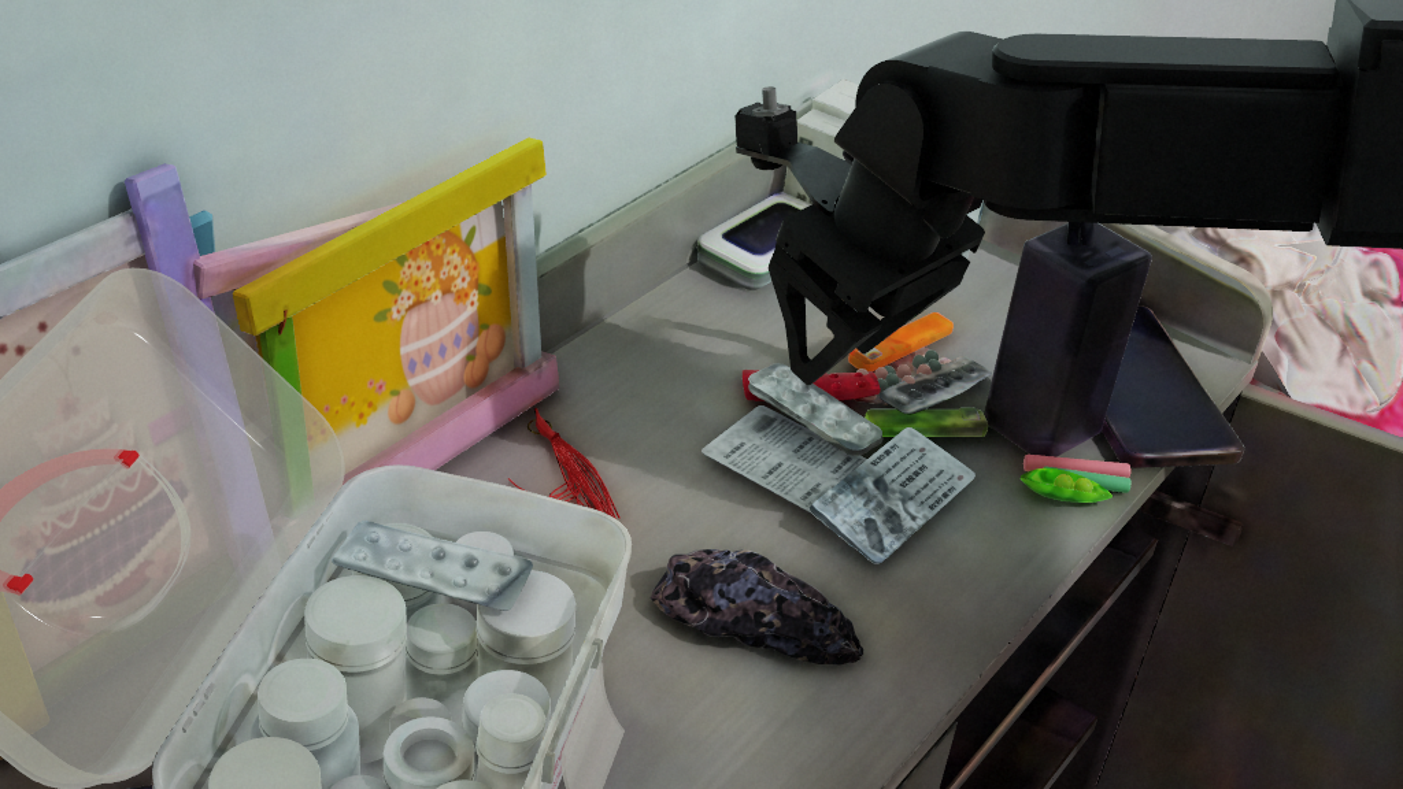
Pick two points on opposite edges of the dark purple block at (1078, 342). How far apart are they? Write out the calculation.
True span ~ 7.3 cm
Endpoints: (1005, 321), (1123, 356)
Span in pixels = sqrt((1123 - 1005)**2 + (356 - 321)**2) = 123 px
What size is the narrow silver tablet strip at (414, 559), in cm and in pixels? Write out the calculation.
True span ~ 8.4 cm
Endpoints: (343, 542), (523, 587)
Span in pixels = sqrt((523 - 343)**2 + (587 - 542)**2) = 186 px
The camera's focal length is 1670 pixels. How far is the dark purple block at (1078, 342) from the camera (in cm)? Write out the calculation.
Depth = focal length * true span / span in pixels = 1670 * 7.3 / 123 = 99.1 cm
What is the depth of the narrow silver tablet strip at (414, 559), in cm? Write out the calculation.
Depth = focal length * true span / span in pixels = 1670 * 8.4 / 186 = 75.4 cm
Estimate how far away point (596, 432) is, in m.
0.954
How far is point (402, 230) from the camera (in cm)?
83.2
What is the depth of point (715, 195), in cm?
109.5
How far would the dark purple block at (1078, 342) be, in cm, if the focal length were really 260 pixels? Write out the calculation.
Depth = focal length * true span / span in pixels = 260 * 7.3 / 123 = 15.4 cm
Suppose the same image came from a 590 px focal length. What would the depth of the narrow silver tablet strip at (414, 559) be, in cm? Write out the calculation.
Depth = focal length * true span / span in pixels = 590 * 8.4 / 186 = 26.6 cm
